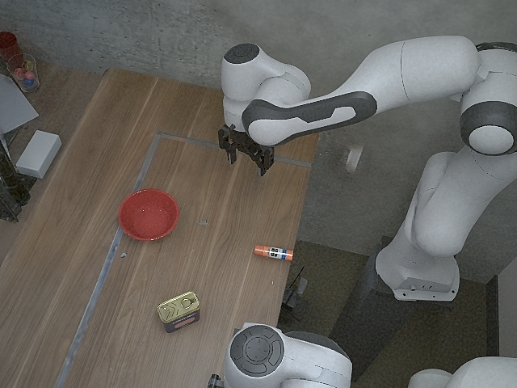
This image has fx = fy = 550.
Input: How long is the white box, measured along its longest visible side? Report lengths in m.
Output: 0.15m
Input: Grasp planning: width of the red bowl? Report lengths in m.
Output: 0.16m
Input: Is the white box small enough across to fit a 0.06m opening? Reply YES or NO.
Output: NO
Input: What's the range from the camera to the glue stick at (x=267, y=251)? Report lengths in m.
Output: 1.49m
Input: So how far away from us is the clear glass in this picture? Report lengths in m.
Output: 1.81m
